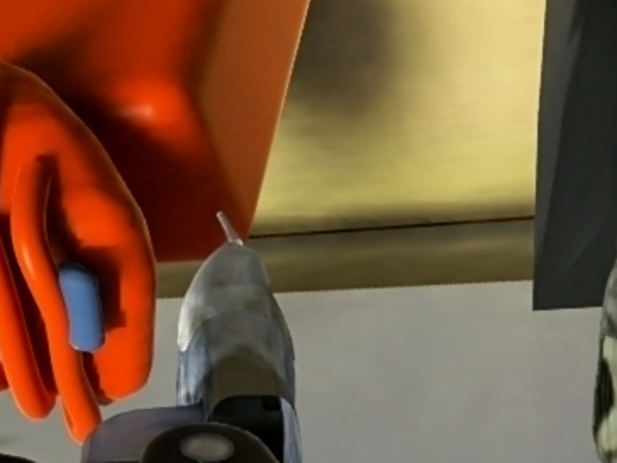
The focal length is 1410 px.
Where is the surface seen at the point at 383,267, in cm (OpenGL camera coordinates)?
(2.4, -1.1, -46.0)

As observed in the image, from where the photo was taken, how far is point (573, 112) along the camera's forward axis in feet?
0.96

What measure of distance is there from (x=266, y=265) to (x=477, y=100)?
96 mm

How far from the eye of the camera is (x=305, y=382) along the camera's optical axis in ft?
1.33

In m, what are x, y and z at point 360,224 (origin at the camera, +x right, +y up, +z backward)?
(0.017, 0.002, -0.474)

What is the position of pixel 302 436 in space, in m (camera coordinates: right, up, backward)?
(-0.002, -0.056, -0.392)

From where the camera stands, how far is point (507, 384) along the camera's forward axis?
1.265 feet

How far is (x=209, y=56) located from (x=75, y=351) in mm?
73

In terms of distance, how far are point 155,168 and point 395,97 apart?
0.14 metres

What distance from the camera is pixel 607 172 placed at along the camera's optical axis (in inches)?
11.17

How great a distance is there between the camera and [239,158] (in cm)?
32.7

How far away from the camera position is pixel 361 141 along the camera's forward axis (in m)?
0.45

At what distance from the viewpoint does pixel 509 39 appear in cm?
40.6

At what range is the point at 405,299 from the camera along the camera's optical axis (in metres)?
0.42

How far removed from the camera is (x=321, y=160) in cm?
45.5
